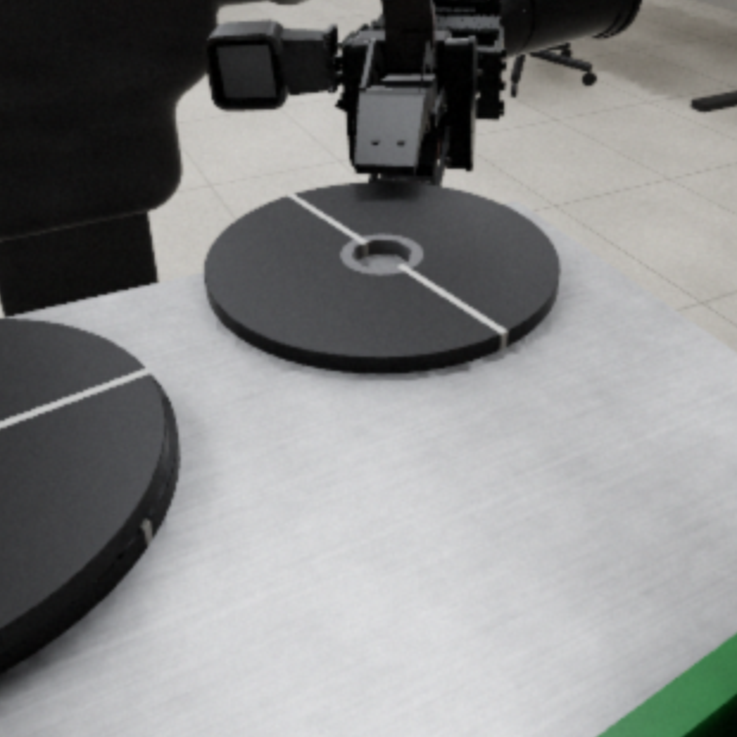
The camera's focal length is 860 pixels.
**Compared with the surface at (574, 731), is the black disc @ (500, 262) closer to the camera?
a) Yes
b) No**
b) No

**Based on this photo, what's the distance between the surface at (243, 362) and the black disc @ (500, 262)?
a) 21.3 centimetres
b) 10.8 centimetres**
b) 10.8 centimetres

**What is the direct line distance between the surface at (231, 79) and the surface at (574, 731)?
a) 44.5 centimetres
b) 75.9 centimetres**
a) 44.5 centimetres

**What distance separates the surface at (196, 379) from the camera?
a) 28.6 centimetres
b) 13.3 centimetres
c) 61.7 centimetres
d) 133.1 centimetres**
a) 28.6 centimetres

**What's the difference between how far the surface at (243, 362) is and how far the surface at (48, 635) is from the camera?
a) 8.7 centimetres
b) 14.1 centimetres**
a) 8.7 centimetres

**So how far is the surface at (395, 531) from the surface at (196, 379)?
a) 5.4 centimetres
b) 9.2 centimetres**
b) 9.2 centimetres

**The surface at (48, 635) to the surface at (341, 685), how far?
a) 4.8 centimetres
b) 6.8 centimetres**
b) 6.8 centimetres

